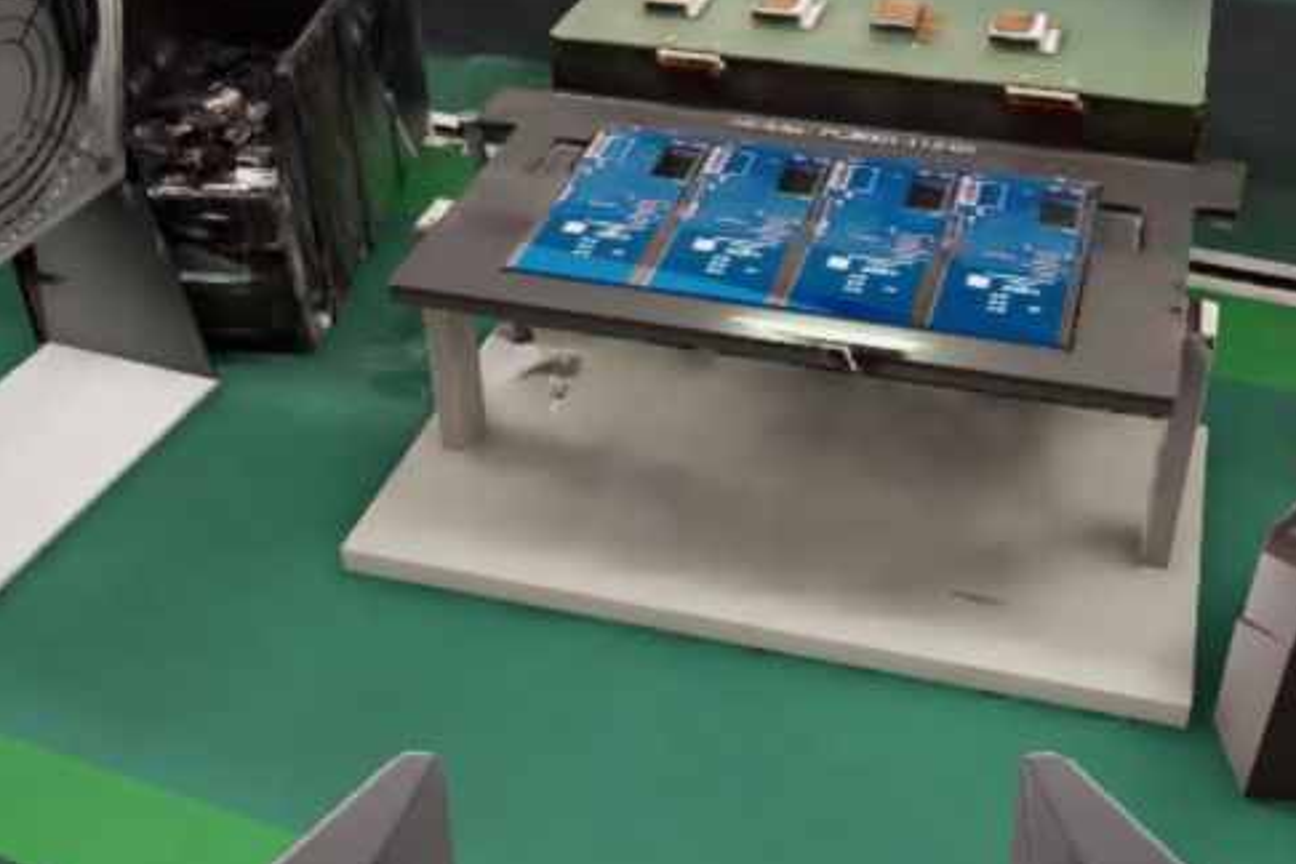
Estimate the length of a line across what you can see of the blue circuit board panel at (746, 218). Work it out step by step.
True size ~ 18.3 cm
Endpoints: (555, 192), (1082, 266)
Size in the image = sqrt((1082 - 555)**2 + (266 - 192)**2) = 532 px
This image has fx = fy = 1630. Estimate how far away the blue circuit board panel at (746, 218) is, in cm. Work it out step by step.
Depth = focal length * true size / size in the image = 1630 * 18.3 / 532 = 56.1 cm
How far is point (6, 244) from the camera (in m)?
0.56
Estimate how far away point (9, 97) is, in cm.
53.6
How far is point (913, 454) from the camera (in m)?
0.62
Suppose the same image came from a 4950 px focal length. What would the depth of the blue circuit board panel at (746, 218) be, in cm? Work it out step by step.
Depth = focal length * true size / size in the image = 4950 * 18.3 / 532 = 170.3 cm
